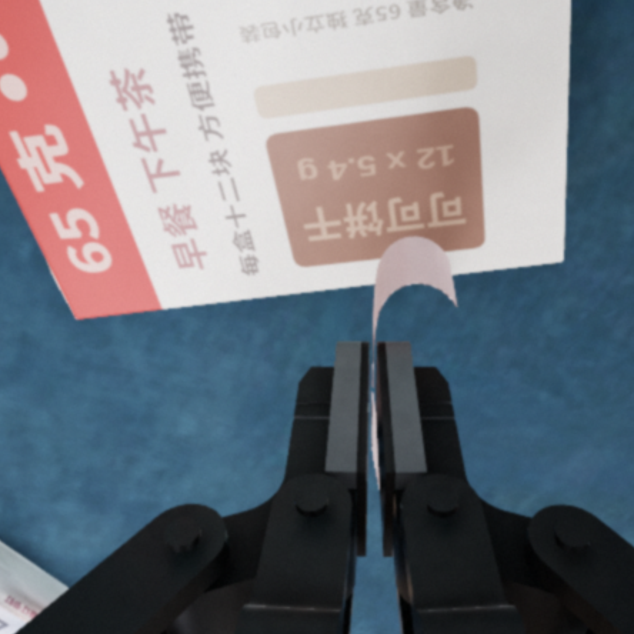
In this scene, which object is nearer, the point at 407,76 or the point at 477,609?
the point at 477,609

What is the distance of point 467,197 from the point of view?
174mm

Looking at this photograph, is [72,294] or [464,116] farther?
[72,294]

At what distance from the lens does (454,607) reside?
0.277 ft

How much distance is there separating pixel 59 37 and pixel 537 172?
0.396 ft

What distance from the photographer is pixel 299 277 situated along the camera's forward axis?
19.3cm

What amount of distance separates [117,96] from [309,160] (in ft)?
0.161

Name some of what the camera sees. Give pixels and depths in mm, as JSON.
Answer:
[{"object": "pink strip", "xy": [403, 263], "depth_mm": 130}, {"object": "cookie box", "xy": [207, 114], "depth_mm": 167}]

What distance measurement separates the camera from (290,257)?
0.622ft

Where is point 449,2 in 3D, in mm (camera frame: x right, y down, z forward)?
(30, -71, 147)

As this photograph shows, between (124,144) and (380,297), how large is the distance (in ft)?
0.281

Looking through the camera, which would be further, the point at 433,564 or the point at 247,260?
the point at 247,260

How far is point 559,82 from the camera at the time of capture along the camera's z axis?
0.155 metres

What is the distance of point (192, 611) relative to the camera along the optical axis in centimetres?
9.7

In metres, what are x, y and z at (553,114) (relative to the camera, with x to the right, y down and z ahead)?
(0.058, -0.050, 0.159)

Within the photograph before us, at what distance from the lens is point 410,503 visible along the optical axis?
99mm

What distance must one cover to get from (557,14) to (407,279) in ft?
0.247

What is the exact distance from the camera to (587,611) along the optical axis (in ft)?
0.280
